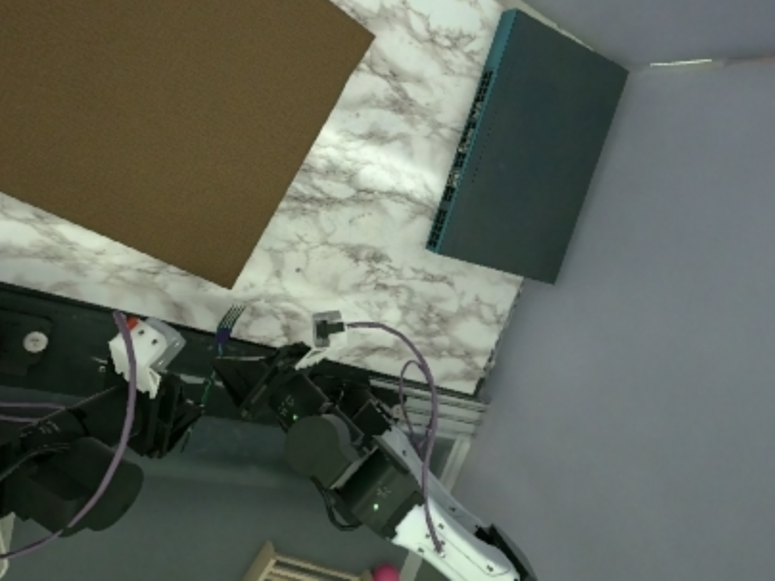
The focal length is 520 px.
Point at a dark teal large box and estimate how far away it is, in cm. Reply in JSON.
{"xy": [545, 77], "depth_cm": 93.4}
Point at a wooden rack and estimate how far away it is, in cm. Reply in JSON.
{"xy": [258, 570], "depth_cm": 93.5}
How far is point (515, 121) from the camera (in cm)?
92.8
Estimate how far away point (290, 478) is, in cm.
95.3
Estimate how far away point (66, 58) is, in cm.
68.4
